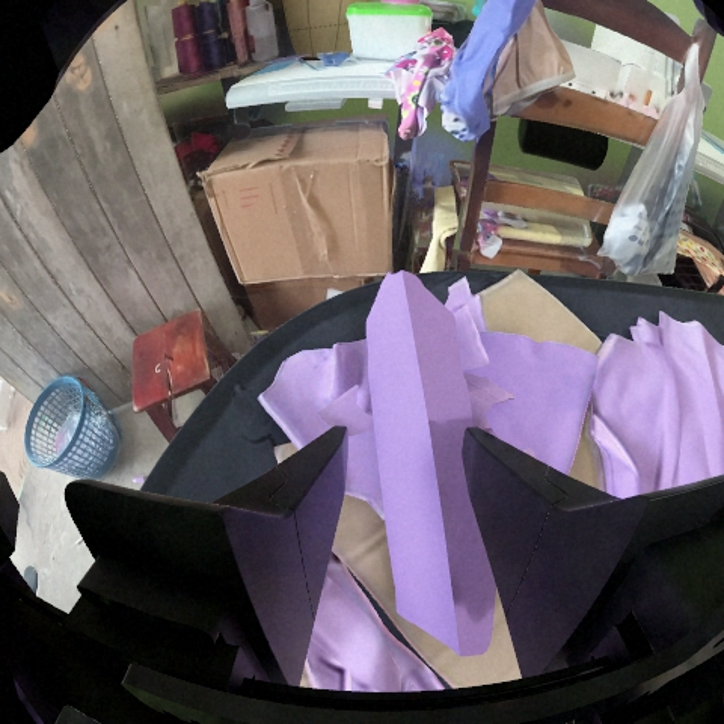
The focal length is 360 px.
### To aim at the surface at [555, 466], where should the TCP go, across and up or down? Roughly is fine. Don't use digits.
right by seven centimetres; down by three centimetres

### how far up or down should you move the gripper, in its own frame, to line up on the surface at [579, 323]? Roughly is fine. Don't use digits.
up by two centimetres

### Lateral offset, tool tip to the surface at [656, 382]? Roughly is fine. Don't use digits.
right by sixteen centimetres

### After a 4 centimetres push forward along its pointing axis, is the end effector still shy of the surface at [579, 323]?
yes

